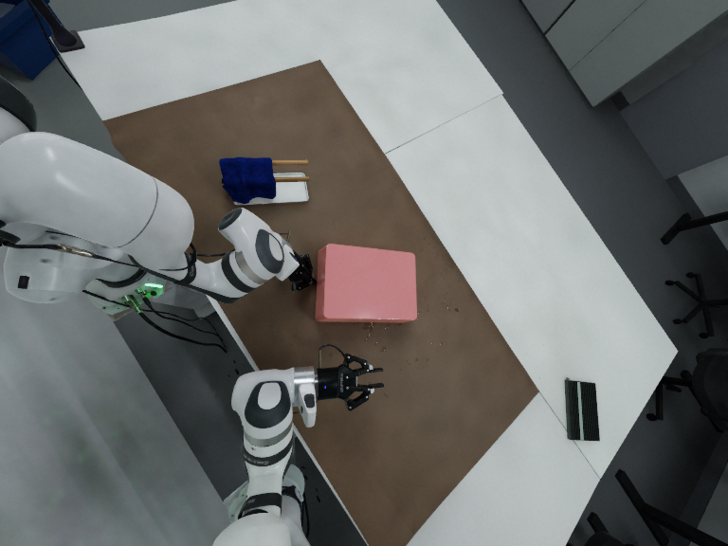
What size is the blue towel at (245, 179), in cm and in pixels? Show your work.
Real size ≈ 14.7 cm
Opposite edges: (221, 182), (273, 176)
Size in pixels = √((273 - 221)² + (182 - 176)²) = 52 px
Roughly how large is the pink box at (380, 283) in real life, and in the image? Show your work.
Real size ≈ 32.3 cm
Opposite edges: (316, 282), (415, 284)
Size in pixels = √((415 - 316)² + (284 - 282)²) = 99 px
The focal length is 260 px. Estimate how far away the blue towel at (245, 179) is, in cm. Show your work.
Distance = focal length × real size / size in pixels = 260 × 14.7 / 52 = 73.5 cm
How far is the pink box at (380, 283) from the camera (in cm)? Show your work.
Distance = focal length × real size / size in pixels = 260 × 32.3 / 99 = 84.8 cm
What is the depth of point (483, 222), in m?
1.120
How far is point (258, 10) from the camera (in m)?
1.055
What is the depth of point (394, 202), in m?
1.018
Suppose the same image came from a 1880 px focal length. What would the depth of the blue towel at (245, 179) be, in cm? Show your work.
Distance = focal length × real size / size in pixels = 1880 × 14.7 / 52 = 531.5 cm
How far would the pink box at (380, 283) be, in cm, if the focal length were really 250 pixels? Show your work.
Distance = focal length × real size / size in pixels = 250 × 32.3 / 99 = 81.6 cm
